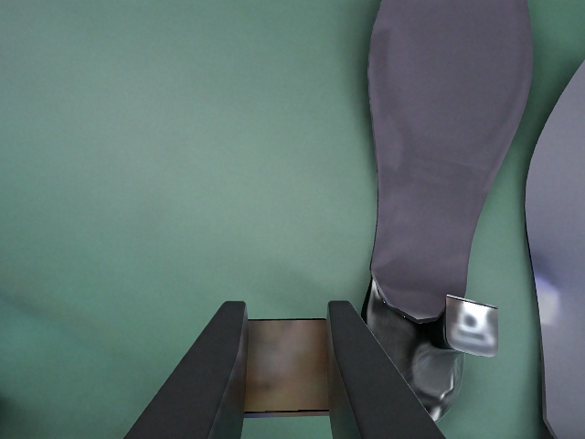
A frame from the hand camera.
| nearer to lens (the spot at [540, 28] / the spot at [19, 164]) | spot at [19, 164] |
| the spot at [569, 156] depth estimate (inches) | 8.7 |
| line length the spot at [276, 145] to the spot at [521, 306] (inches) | 5.1 |
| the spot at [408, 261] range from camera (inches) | 8.3 |
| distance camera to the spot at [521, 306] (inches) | 8.5 |
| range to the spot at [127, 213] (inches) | 7.9 |
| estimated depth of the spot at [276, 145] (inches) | 8.4 |
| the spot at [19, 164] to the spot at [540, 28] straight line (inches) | 9.9 |
